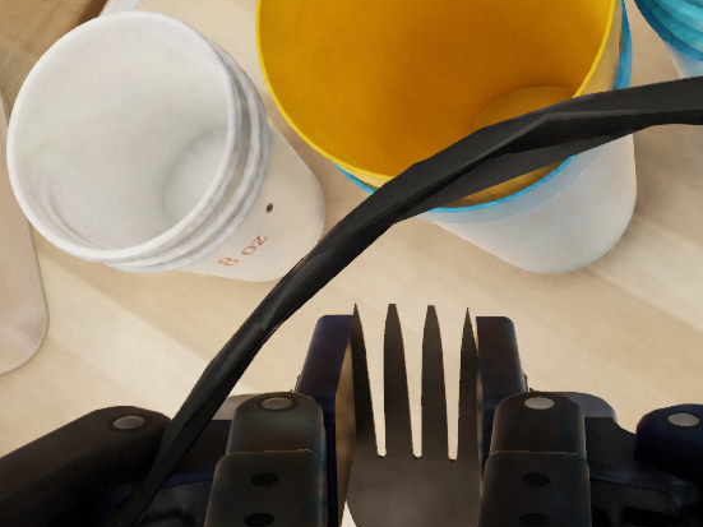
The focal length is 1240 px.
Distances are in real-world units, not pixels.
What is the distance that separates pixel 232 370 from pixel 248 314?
0.34 meters

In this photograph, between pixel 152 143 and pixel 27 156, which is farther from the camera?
pixel 152 143

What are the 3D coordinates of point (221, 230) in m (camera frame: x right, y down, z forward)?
(-0.042, -0.011, 0.409)

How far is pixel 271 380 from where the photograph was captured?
1.597ft

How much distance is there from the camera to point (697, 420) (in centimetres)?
15.7

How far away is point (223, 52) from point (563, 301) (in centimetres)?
15.3

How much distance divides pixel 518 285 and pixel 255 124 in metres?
0.12

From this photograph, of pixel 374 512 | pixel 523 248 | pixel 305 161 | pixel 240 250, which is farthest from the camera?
pixel 305 161

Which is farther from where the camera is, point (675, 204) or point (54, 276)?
point (54, 276)

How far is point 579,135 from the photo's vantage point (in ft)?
0.47

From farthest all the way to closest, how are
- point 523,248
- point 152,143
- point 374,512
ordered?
point 152,143, point 523,248, point 374,512

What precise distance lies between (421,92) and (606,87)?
106 millimetres

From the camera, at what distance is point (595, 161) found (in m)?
0.33

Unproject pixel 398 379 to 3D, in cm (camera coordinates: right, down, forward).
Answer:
(0.8, 1.9, 20.5)

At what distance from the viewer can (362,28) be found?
1.191 ft

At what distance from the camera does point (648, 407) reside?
0.44 metres

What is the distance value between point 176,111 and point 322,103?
0.439 feet

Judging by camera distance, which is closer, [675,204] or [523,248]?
[523,248]

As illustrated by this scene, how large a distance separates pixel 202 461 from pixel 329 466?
0.02 metres

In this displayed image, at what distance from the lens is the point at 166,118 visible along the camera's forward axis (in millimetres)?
460

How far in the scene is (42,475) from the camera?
0.15 meters

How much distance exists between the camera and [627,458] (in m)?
0.16

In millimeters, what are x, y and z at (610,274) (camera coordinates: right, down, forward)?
(95, 4, 451)
